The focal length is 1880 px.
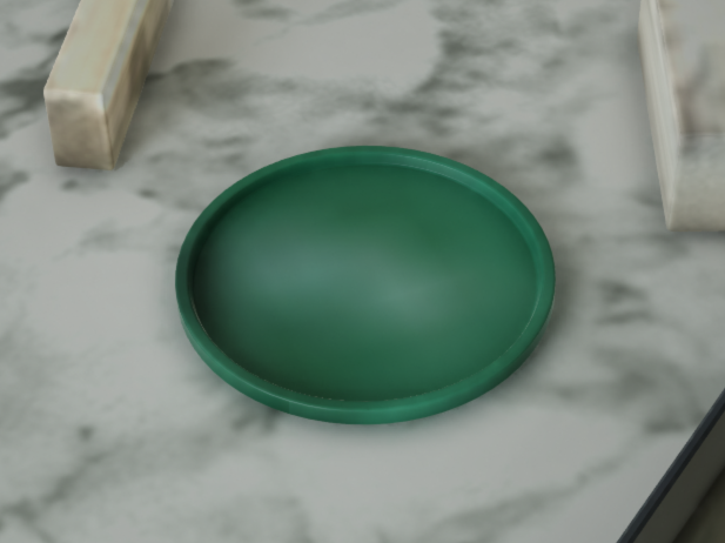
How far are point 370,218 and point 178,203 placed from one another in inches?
1.89

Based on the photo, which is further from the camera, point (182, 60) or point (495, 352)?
point (182, 60)

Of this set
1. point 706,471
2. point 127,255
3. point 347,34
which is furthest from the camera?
point 347,34

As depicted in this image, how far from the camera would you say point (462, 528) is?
0.388 metres

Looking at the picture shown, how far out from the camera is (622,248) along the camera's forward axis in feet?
1.467

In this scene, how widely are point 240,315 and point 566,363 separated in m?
0.075

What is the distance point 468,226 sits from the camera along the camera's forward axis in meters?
0.450

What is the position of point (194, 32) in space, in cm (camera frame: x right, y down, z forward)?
(-4.6, -6.5, 51.0)

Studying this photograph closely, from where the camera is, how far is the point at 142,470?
400 mm

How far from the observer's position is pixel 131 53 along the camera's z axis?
47.5 cm

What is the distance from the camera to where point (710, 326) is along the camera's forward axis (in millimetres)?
429

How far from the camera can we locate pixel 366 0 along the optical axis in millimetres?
519

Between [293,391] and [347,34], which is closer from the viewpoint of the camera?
[293,391]

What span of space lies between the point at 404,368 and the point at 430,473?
0.029 metres

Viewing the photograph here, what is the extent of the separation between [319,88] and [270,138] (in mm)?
23

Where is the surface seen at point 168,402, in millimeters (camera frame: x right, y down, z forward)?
(-43, 29, 414)

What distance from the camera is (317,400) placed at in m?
0.407
